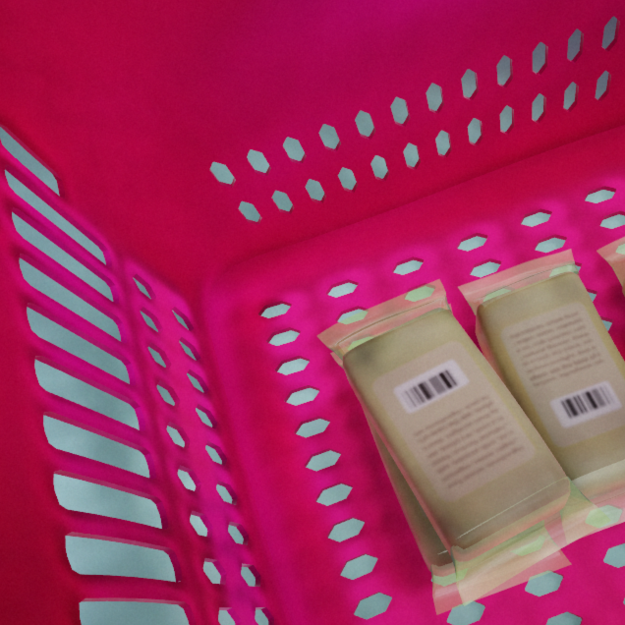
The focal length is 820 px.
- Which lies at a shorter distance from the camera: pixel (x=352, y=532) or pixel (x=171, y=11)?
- Pixel (x=171, y=11)
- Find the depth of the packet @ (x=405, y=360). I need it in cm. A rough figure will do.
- 23 centimeters
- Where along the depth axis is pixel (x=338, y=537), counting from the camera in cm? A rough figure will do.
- 27 centimeters
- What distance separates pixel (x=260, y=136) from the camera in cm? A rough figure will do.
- 26 centimeters
